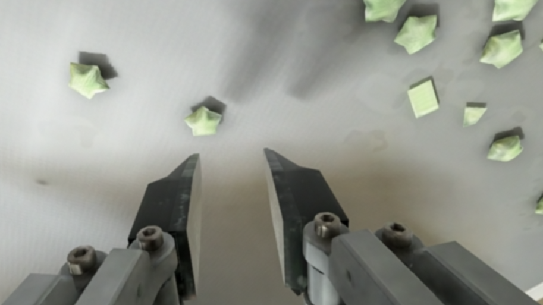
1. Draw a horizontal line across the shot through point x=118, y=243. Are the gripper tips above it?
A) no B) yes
B
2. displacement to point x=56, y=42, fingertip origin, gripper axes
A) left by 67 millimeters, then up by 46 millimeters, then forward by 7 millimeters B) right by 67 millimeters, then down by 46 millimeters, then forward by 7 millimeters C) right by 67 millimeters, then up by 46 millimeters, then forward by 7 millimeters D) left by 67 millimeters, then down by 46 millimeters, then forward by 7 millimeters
A
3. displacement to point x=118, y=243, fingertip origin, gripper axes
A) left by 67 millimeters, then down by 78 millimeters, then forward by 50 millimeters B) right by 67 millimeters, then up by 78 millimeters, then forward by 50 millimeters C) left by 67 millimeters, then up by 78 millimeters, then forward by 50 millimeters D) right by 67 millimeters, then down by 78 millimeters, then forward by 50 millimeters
A
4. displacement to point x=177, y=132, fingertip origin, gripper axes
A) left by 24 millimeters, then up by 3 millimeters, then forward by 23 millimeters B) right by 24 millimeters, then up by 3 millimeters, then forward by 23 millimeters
A
